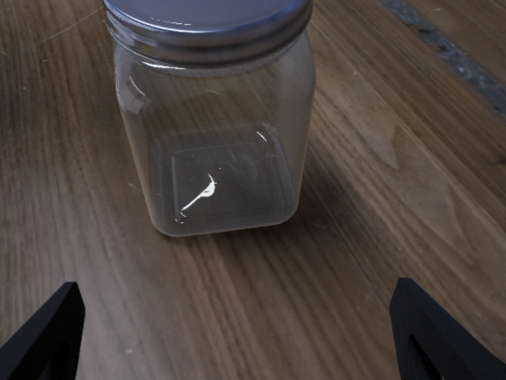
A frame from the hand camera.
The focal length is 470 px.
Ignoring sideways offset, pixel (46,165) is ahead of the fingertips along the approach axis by 15.4 cm.
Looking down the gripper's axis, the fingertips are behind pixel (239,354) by 3.6 cm.
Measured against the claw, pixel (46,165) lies left.
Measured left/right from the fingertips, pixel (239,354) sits 0.3 cm to the right.
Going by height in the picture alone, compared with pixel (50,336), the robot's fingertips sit higher.
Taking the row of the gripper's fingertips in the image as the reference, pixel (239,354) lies below it.
